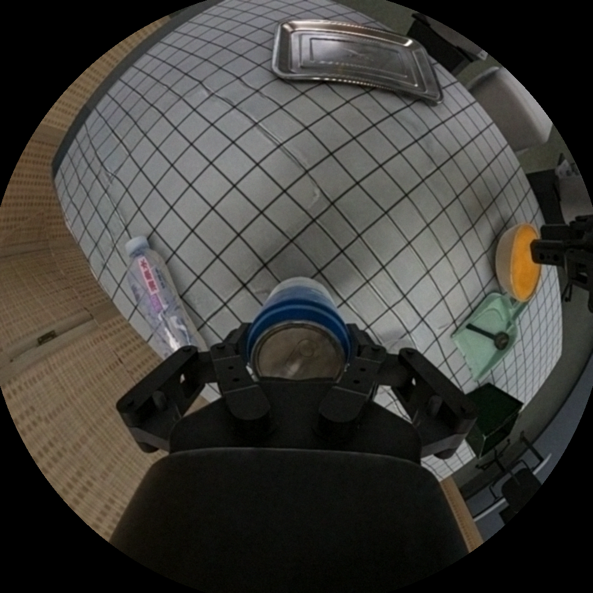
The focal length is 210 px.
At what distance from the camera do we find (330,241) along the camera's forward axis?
239mm

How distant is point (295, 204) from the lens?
0.229 metres

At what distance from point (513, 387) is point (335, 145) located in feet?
2.142

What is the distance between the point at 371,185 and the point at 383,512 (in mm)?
272

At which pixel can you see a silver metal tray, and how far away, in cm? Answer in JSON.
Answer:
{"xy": [373, 71], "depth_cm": 17.0}

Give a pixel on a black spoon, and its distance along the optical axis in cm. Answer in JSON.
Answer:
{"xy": [502, 344], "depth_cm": 25.9}

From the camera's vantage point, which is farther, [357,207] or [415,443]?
[357,207]

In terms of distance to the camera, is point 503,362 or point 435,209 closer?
point 435,209

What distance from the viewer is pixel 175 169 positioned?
8.56 inches

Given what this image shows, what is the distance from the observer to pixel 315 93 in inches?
7.45

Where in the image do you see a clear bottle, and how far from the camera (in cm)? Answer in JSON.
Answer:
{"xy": [158, 305], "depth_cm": 20.9}

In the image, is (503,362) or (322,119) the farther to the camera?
(503,362)

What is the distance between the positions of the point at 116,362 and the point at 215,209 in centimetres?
45.9

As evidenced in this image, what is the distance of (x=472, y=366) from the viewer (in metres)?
0.276

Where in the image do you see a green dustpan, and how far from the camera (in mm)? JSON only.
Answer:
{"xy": [492, 320], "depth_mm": 256}

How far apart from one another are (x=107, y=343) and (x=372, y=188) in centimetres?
64.6

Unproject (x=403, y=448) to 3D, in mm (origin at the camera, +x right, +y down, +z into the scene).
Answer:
(31, 44, 45)

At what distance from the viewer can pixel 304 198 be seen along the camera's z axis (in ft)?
0.746

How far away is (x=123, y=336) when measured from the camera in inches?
17.58

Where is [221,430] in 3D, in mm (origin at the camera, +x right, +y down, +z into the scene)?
(-23, 41, 54)

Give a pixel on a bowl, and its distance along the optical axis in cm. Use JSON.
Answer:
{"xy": [516, 257], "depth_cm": 18.0}

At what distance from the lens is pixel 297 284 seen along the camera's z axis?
0.561 feet
